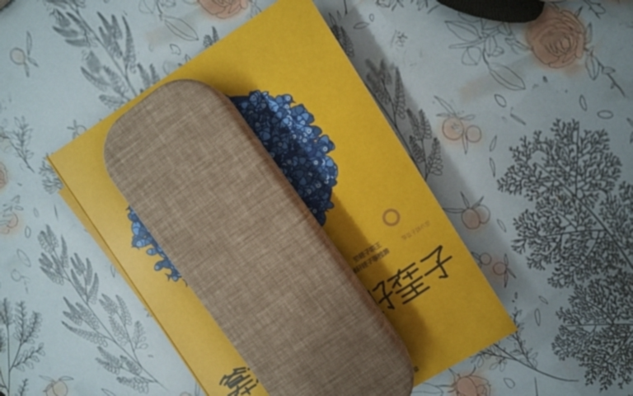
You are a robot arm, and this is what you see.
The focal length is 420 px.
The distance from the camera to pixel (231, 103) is 18.1 cm.
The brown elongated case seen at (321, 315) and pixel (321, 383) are 2.9 cm apart.
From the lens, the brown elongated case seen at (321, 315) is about 17.4 cm away.
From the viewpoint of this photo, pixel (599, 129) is 21.2 cm away.
